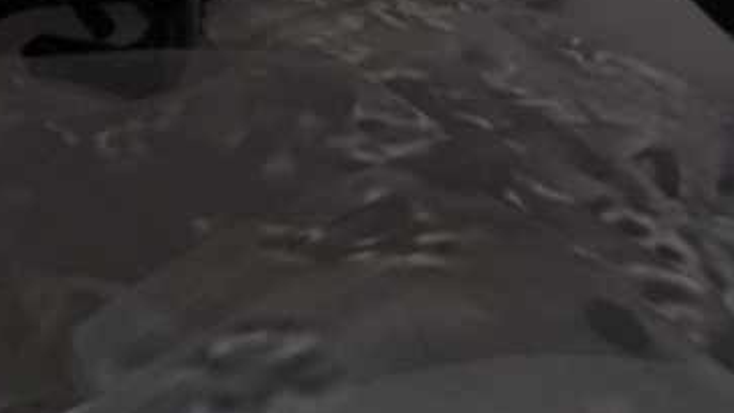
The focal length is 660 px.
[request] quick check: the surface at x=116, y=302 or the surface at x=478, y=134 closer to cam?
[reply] The surface at x=116, y=302 is in front.
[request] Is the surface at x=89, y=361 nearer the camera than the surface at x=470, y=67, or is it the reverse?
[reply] The surface at x=89, y=361 is closer to the camera.
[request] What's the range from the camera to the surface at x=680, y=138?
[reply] 22.9 centimetres, roughly.
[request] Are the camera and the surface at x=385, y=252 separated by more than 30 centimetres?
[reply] no
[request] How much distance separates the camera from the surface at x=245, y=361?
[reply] It's 9.4 centimetres away.
